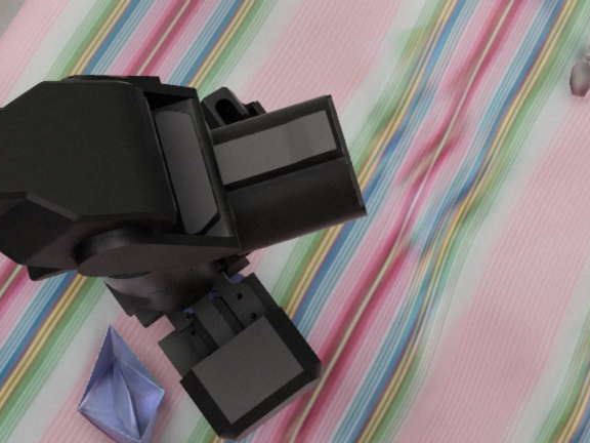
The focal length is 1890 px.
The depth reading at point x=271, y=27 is 112.3 centimetres.
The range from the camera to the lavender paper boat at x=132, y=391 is 102.2 centimetres.
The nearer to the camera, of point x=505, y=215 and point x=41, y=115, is point x=41, y=115.
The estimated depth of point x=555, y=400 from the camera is 105.4 centimetres.
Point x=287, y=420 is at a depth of 103.0 centimetres.
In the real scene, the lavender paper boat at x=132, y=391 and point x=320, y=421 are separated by 10.4 centimetres, point to point.
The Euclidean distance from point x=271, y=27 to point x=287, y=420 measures 24.3 centimetres.
